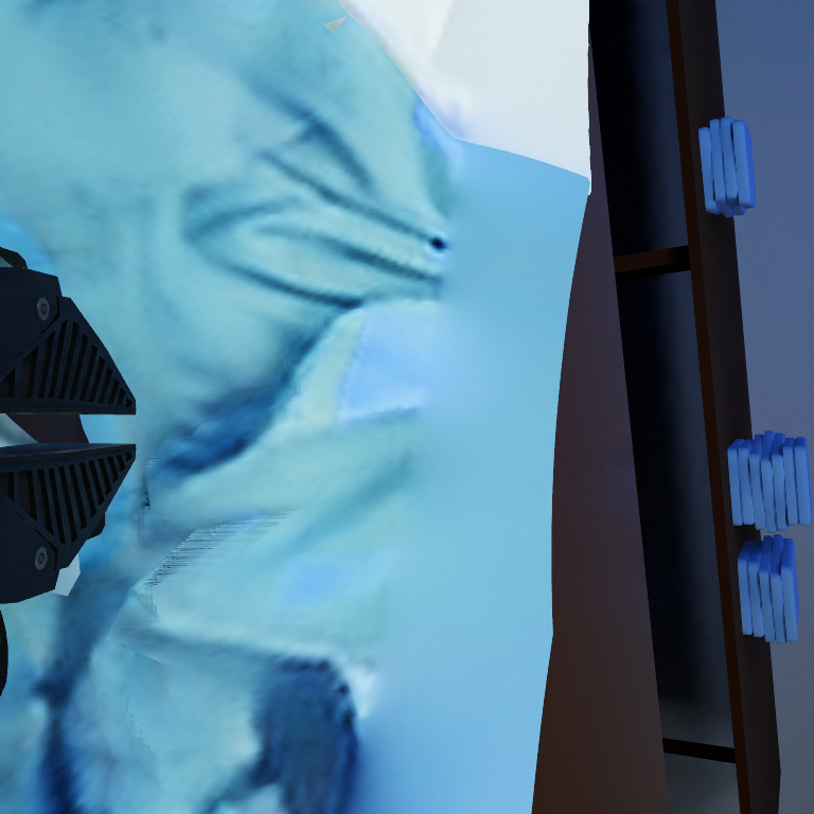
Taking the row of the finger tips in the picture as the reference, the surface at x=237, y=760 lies below it.
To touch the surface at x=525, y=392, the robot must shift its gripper 14.2 centimeters to the right, 1.5 centimeters up and 17.2 centimeters forward.
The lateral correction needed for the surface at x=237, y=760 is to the right.
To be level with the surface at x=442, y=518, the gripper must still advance 11.9 centimeters.
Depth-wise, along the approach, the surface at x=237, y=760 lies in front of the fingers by 4.5 centimeters.
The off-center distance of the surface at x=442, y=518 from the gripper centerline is 9.9 centimeters to the right.
